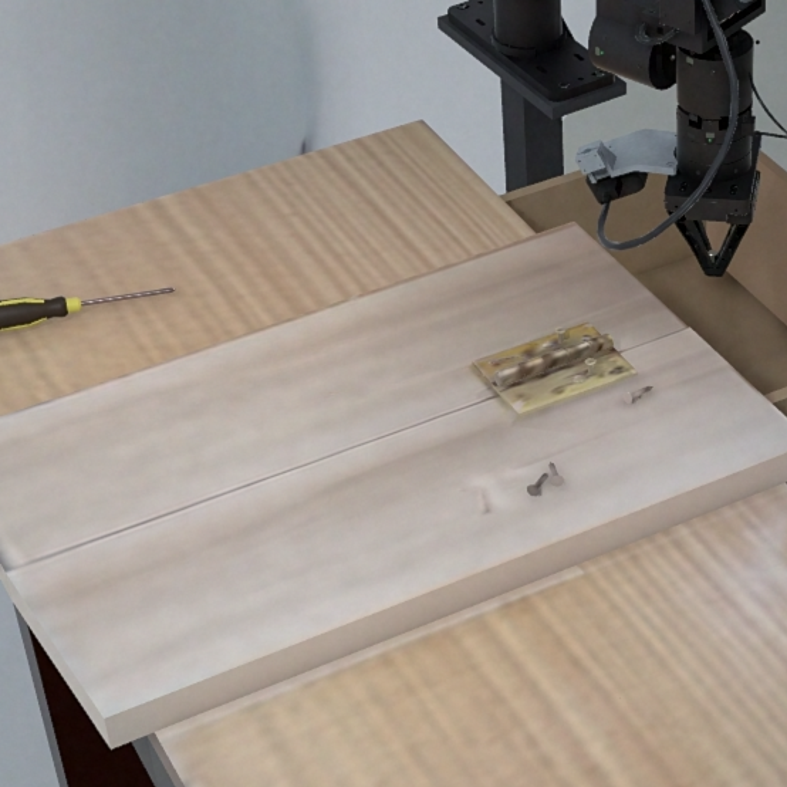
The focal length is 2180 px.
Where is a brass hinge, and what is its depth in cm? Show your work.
Location: (560, 367)
Edges: (494, 387), (613, 346)
Size in the image = √((613 − 494)² + (387 − 346)²) = 126 px
Real size ≈ 9.8 cm
Distance = focal length × real size / size in the image = 2180 × 9.8 / 126 = 169.6 cm
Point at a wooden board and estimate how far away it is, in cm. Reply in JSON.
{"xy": [411, 355], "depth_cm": 165.6}
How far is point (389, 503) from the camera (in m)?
1.520
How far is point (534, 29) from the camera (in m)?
1.990
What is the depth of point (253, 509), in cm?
152.0
